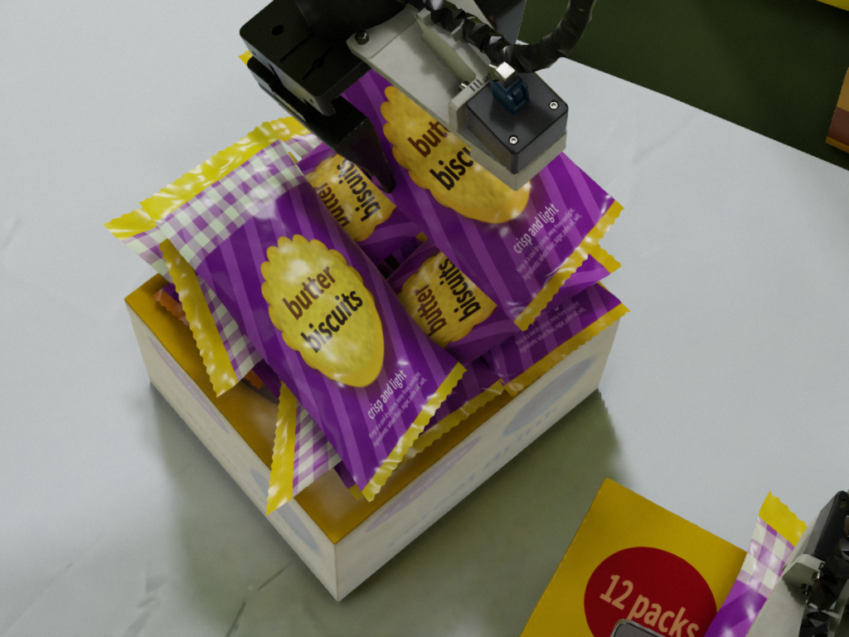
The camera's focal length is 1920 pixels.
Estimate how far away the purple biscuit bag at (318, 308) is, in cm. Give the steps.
Physical span ≈ 17.4 cm
Endpoints: (205, 160), (417, 436)
Apparent span = sqrt((417 - 205)^2 + (436 - 160)^2) = 348 px
Distance = focal length * physical span / apparent span = 1920 * 17.4 / 348 = 96.0 cm
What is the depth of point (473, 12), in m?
0.780
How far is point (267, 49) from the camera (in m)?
0.805
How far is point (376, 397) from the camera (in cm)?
89.4
